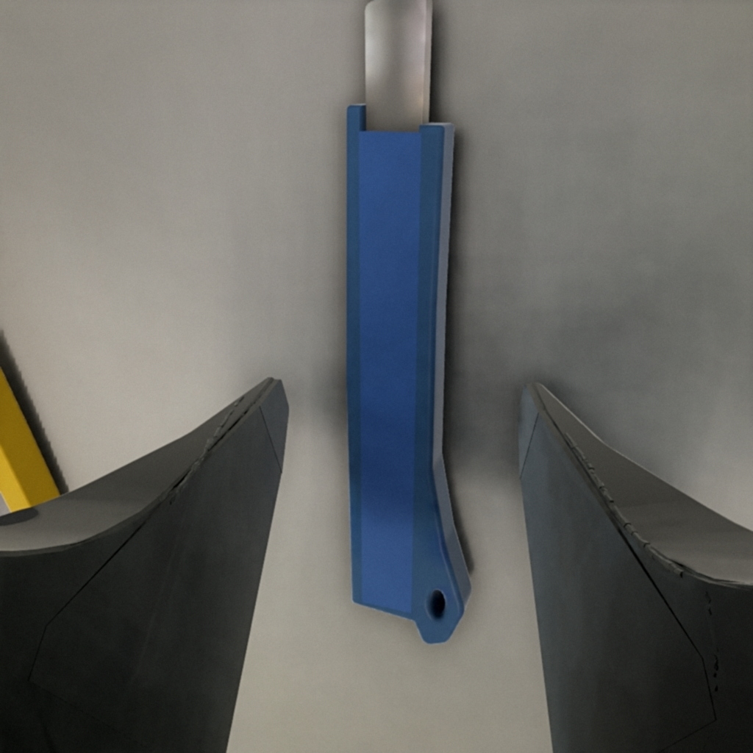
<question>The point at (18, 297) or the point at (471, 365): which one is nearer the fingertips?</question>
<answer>the point at (471, 365)</answer>
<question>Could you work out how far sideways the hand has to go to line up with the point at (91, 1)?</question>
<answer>left: 68 mm</answer>
